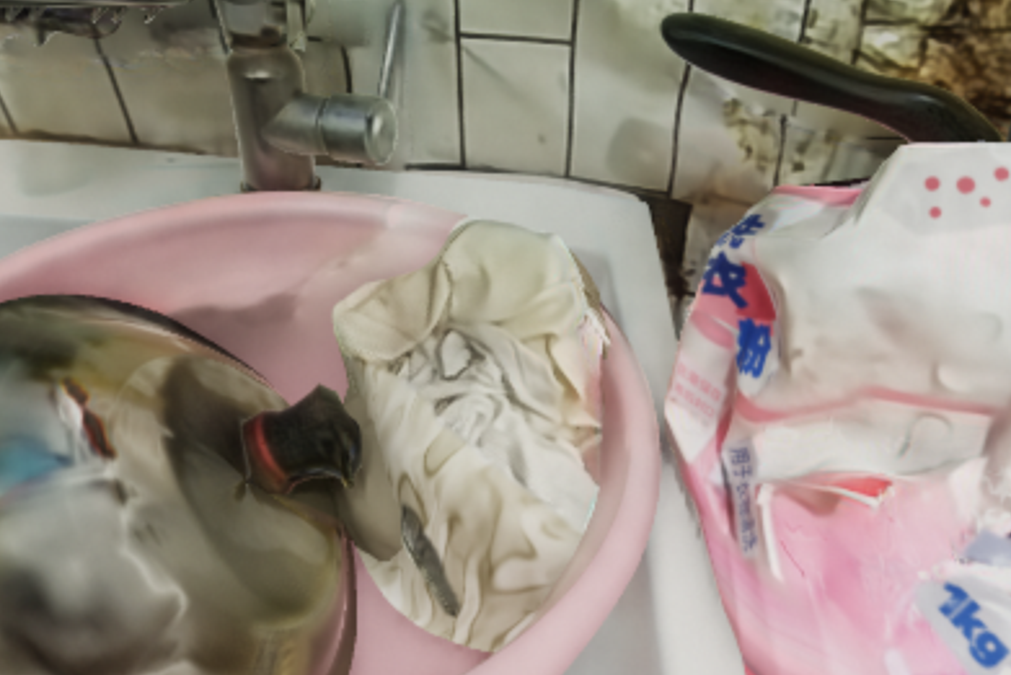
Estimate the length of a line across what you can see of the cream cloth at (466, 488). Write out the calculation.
Physical span: about 23.0 cm
Endpoints: (462, 643), (475, 217)
Span in the image = sqrt((475 - 462)^2 + (643 - 217)^2) = 426 px
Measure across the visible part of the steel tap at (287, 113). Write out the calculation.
Physical span: about 5.4 cm
Endpoints: (235, 120), (322, 109)
Span in the image = sqrt((322 - 235)^2 + (120 - 109)^2) = 88 px
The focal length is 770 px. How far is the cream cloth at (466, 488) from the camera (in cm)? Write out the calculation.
Distance = focal length * physical span / span in the image = 770 * 23.0 / 426 = 41.6 cm
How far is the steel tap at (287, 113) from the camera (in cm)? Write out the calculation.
Distance = focal length * physical span / span in the image = 770 * 5.4 / 88 = 47.2 cm
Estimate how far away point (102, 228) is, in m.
0.42
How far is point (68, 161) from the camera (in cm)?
50.5
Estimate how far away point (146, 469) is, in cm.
32.6
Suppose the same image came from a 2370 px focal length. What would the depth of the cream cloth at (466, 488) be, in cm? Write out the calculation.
Distance = focal length * physical span / span in the image = 2370 * 23.0 / 426 = 128.0 cm
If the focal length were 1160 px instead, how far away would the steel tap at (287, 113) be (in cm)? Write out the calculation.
Distance = focal length * physical span / span in the image = 1160 * 5.4 / 88 = 71.2 cm
